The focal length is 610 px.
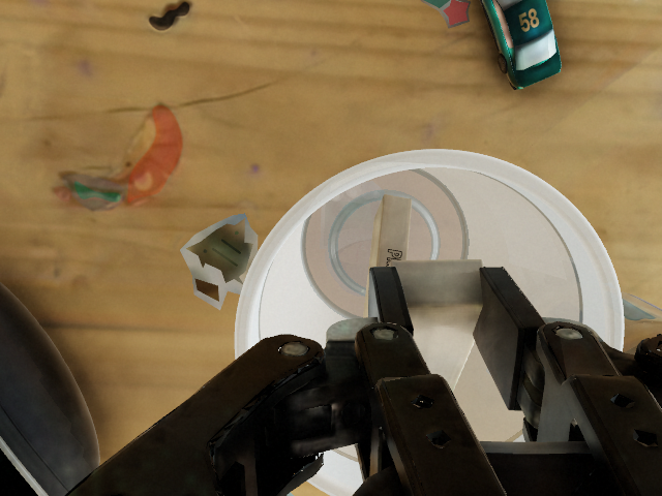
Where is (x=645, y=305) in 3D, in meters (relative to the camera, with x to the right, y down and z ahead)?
(0.136, 0.025, 0.265)

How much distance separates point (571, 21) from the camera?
0.29 m

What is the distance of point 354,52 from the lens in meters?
0.29

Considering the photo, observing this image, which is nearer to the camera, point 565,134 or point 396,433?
point 396,433

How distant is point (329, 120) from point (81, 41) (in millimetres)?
124

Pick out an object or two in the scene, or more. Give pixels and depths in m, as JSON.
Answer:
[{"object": "green toy car", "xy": [530, 24], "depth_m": 0.275}]

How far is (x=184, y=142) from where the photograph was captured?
0.997 feet

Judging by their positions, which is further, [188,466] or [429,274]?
[429,274]

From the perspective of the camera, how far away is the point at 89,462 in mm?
297

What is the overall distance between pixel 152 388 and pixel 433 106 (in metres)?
0.21

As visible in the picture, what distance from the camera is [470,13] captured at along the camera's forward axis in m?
0.29

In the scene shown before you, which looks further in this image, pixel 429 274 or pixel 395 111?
pixel 395 111

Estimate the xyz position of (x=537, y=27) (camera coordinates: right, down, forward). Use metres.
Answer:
(0.093, -0.099, 0.275)

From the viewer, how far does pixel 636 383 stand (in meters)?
0.10

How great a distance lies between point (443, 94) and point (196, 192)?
0.433 ft

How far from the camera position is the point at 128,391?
0.33 m

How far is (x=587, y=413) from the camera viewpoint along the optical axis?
94 mm

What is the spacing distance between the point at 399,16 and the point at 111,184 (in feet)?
0.54
